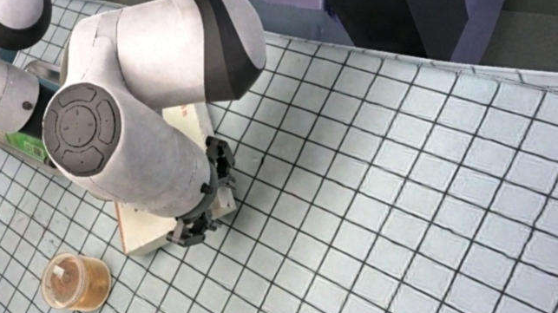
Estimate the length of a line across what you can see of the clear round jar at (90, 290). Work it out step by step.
Real span ≈ 7.9 cm
Edge pixels: (86, 311), (97, 258)
Apparent span = √((97 − 86)² + (311 − 258)²) = 54 px
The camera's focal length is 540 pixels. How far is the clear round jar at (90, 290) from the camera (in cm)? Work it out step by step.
Distance = focal length × real span ÷ apparent span = 540 × 7.9 ÷ 54 = 79.0 cm
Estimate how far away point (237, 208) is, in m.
0.745
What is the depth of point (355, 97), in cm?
70.0
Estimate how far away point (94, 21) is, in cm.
46.9
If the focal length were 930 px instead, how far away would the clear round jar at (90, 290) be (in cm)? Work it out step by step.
Distance = focal length × real span ÷ apparent span = 930 × 7.9 ÷ 54 = 136.1 cm
